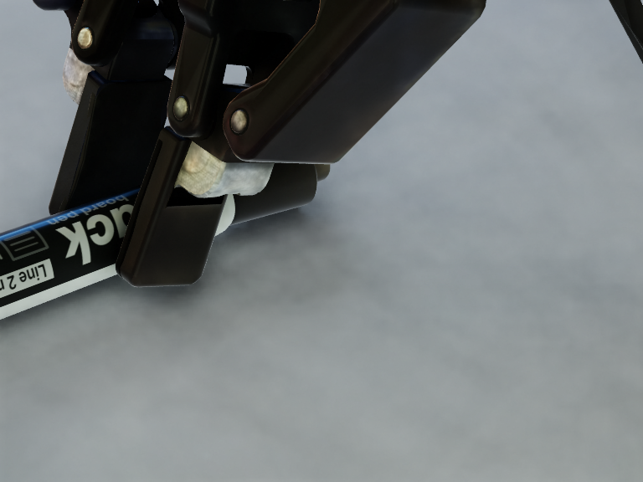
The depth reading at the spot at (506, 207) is 562 mm.
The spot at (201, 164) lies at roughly 493 mm from the camera.
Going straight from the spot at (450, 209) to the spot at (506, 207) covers 14 mm.
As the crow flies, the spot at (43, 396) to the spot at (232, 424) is 41 mm.
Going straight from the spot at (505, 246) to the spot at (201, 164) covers 90 mm.
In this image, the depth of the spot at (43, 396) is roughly 487 mm.
